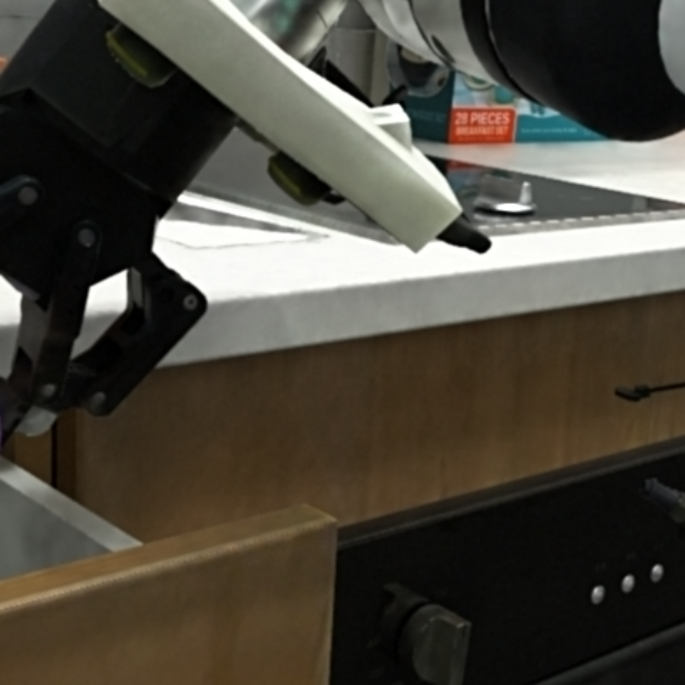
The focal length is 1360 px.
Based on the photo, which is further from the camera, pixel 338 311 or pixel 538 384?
pixel 538 384

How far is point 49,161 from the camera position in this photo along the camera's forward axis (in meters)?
0.451

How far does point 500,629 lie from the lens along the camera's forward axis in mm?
792

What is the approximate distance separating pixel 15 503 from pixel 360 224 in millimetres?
305

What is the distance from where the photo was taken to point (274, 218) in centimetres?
84.0

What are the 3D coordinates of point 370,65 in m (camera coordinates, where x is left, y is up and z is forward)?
(-0.030, 0.295, 1.439)

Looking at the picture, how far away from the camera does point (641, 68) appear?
42.6 cm

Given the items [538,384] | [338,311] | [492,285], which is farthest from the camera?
[538,384]

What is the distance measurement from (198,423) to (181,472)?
25 millimetres

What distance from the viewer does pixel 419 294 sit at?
69.6 cm

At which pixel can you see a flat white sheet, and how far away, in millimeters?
(187,228), 778 millimeters

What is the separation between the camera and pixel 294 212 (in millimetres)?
838

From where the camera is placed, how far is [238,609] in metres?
0.447

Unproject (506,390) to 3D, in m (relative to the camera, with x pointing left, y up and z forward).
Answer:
(-0.096, -0.028, 0.789)

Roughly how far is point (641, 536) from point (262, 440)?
30.4 centimetres

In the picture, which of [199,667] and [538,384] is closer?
[199,667]

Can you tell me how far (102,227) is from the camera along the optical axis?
0.467 meters

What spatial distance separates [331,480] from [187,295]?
9.78 inches
